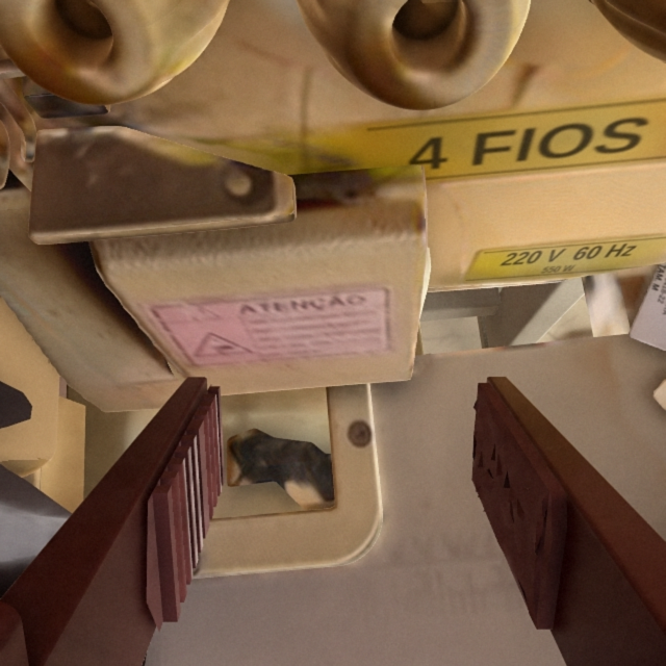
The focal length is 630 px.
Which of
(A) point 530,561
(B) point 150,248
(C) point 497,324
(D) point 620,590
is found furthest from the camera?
(C) point 497,324

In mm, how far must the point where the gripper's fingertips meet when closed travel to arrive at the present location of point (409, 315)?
56

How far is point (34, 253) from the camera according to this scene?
0.513 feet

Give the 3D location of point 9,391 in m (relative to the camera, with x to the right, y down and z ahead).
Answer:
(-0.078, 0.014, 0.153)

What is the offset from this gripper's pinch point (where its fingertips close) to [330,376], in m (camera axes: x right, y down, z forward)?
(-0.004, -0.005, 0.087)

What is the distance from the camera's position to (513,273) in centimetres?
20.8

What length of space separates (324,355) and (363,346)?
0.044 feet

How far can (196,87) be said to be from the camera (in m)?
0.113

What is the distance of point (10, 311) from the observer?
0.173m

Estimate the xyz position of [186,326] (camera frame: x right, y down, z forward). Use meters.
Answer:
(-0.039, -0.002, 0.171)

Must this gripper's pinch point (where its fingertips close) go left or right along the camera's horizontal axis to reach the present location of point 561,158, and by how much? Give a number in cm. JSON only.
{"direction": "right", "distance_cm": 4.8}

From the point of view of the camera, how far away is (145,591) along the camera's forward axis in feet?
0.272

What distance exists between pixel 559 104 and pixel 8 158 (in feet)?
0.355

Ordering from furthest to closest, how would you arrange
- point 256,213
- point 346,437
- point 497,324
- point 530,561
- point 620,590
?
point 497,324, point 346,437, point 256,213, point 530,561, point 620,590

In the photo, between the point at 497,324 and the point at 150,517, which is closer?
the point at 150,517

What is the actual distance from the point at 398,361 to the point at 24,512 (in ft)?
0.378

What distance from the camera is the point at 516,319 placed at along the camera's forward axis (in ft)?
2.682

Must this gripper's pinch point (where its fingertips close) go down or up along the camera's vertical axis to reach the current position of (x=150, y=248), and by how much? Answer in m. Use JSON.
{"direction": "up", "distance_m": 0.038}

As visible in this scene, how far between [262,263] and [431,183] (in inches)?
1.71

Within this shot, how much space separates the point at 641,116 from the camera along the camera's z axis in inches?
5.01

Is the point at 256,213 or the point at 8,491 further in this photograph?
the point at 8,491

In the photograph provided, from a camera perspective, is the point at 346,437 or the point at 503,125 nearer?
the point at 503,125

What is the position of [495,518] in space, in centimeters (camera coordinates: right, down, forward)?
(2.8, 3.2, 10.7)

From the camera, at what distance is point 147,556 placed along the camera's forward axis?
81 millimetres

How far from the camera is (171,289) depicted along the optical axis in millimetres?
153

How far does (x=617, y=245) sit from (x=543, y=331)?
653 mm

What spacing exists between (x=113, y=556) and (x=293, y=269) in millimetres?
87
